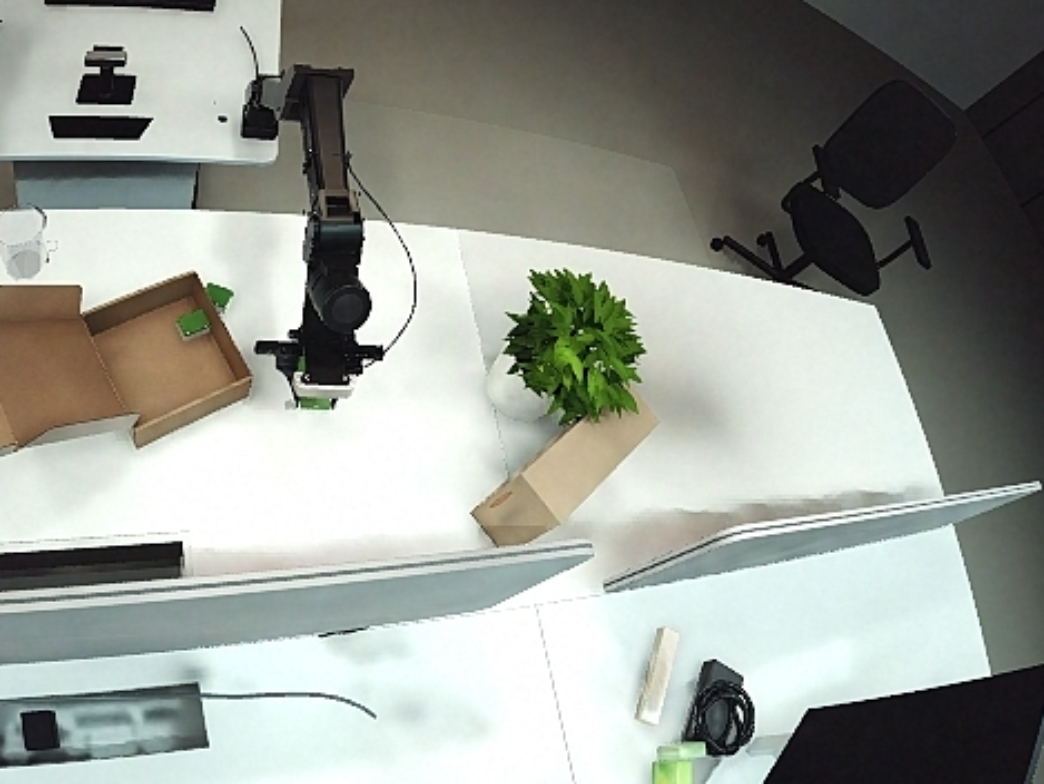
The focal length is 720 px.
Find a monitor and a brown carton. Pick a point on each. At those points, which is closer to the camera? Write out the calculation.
Monitor: at (889, 756), depth ≈ 87.8 cm
Brown carton: at (504, 520), depth ≈ 104.5 cm
Depths: 87.8 < 104.5
Closer: monitor
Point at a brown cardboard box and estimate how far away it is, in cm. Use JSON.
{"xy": [56, 366], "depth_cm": 77.3}
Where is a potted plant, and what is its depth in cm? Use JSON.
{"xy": [579, 381], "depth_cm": 98.4}
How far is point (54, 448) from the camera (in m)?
0.833
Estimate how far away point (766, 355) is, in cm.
160.2
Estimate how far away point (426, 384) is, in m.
1.144
